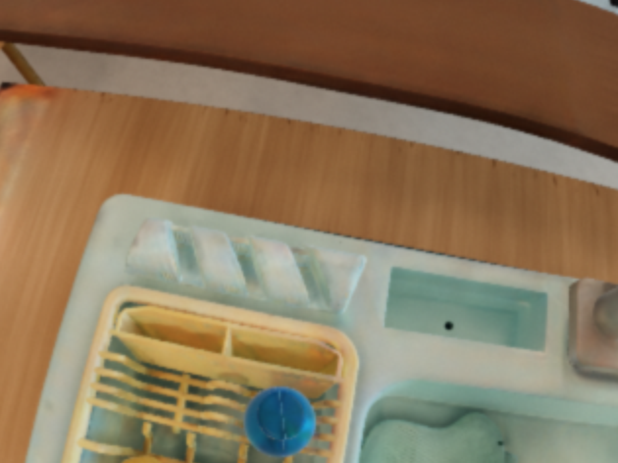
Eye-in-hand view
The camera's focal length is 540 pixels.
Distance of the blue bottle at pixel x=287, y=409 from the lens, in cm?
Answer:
18.3 centimetres.
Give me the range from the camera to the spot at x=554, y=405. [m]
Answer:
0.274 metres.
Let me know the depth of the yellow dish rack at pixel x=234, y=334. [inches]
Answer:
10.4 inches.
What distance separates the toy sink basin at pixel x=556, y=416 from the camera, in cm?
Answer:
30.4 centimetres.
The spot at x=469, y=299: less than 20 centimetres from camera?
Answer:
Nope.
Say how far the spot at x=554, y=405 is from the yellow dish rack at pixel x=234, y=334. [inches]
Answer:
7.2 inches.
